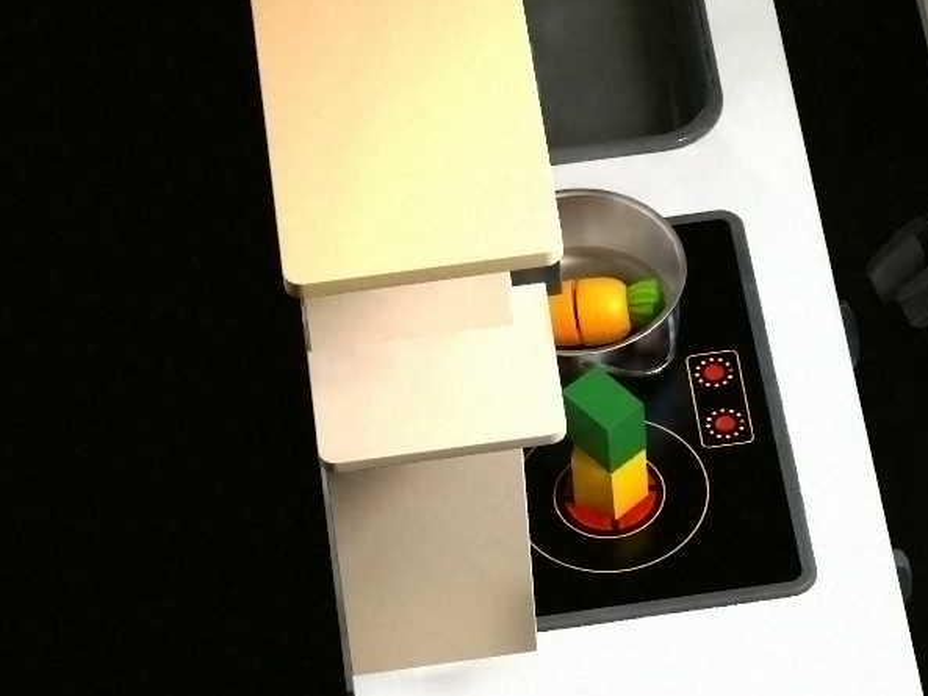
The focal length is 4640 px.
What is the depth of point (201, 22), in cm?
353.6
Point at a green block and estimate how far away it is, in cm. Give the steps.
Location: (589, 402)
Endpoints: (566, 387), (641, 451)
Span in pixels = √((641 - 566)² + (451 - 387)²) = 99 px
Real span ≈ 5.5 cm
Distance = focal length × real span / span in pixels = 4640 × 5.5 / 99 = 257.8 cm
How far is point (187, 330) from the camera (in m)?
3.34
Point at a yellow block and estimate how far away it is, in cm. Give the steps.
Location: (595, 493)
Endpoints: (572, 480), (647, 487)
Span in pixels = √((647 - 572)² + (487 - 480)²) = 75 px
Real span ≈ 4.2 cm
Distance = focal length × real span / span in pixels = 4640 × 4.2 / 75 = 259.8 cm
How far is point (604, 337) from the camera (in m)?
2.56
